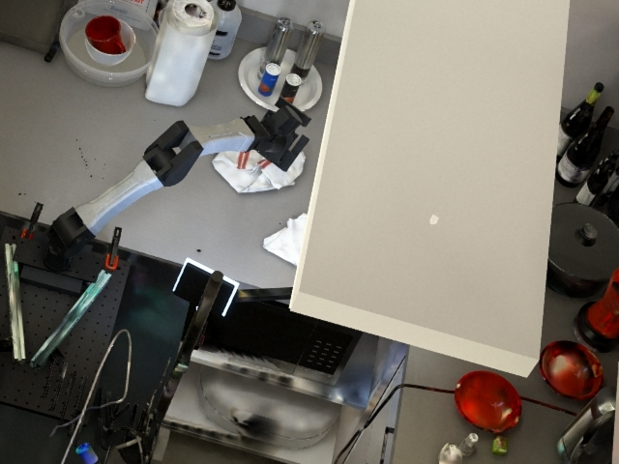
Operator: How much distance separates the camera from the spot at pixel [241, 45]? Reply in plain English.
Robot: About 4.68 meters from the camera.
Operator: Judging from the image, how far is the white paper towel roll at [186, 48] from the red bowl at [498, 404]? Reply in plain English.
Robot: Close to 1.16 meters.
Operator: Where along the depth axis is the white paper towel roll at [186, 48], counting from the camera? Reply in plain English.
Robot: Roughly 4.32 meters.
Operator: does the camera sit more than 3 meters from the red bowl at [498, 404]
Robot: yes
Operator: Please verify whether the lens is less than 7 meters from the spot at pixel [0, 259].
Robot: yes
Operator: The spot at pixel [244, 395] is less than 3 meters from camera, true?
Robot: no
Operator: Does the spot at pixel [525, 405] sit beyond the 2 meters mark from the camera?
Robot: yes
Operator: Length of the straight line joining the spot at pixel [525, 405] and the spot at pixel [244, 395]? Reply in plain English.
Robot: 0.90 meters
